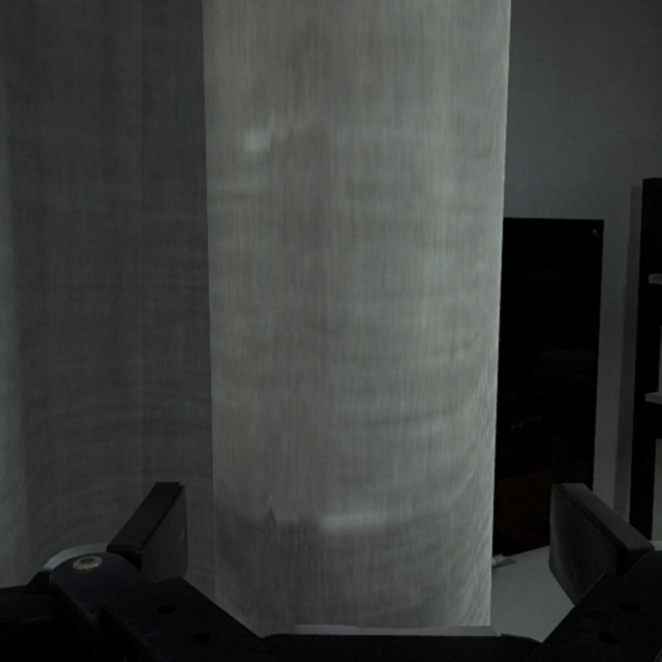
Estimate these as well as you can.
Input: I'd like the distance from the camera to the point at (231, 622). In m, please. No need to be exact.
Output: 0.09 m
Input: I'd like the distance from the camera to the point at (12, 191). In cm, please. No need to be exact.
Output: 20 cm
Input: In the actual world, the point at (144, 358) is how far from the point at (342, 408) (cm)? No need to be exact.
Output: 14 cm
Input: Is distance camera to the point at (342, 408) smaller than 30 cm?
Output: yes
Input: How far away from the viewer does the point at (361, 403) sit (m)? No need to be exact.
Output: 0.14 m
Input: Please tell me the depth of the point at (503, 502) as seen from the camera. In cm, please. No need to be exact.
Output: 175 cm
